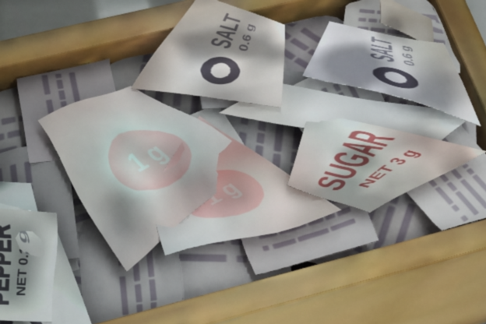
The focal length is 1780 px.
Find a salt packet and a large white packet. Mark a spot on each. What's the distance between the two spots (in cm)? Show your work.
Salt packet: at (233, 60), depth ≈ 46.6 cm
Large white packet: at (121, 202), depth ≈ 44.2 cm
Difference across the image ≈ 4.6 cm
Depth difference = 46.6 - 44.2 = 2.4 cm
Straight-line distance = sqrt(difference across the image^2 + depth difference^2) = sqrt(4.6^2 + 2.4^2) = 5.2 cm
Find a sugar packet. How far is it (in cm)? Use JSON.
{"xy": [334, 155], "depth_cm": 45.5}
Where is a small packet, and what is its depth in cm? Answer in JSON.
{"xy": [245, 191], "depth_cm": 44.9}
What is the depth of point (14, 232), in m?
0.43
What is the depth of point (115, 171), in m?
0.45
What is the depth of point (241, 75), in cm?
46.4
